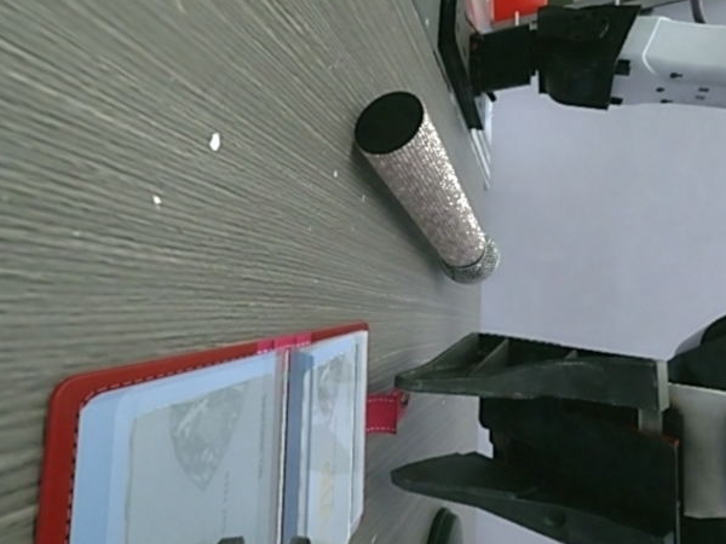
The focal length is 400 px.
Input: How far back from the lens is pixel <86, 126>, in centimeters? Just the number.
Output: 8.2
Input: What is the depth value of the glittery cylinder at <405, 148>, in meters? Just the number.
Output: 0.194
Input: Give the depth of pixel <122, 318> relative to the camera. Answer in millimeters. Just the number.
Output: 93
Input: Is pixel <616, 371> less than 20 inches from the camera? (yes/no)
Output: Yes.
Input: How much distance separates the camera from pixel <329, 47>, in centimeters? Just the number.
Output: 18.3
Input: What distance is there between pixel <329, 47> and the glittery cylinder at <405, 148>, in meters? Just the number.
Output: 0.059
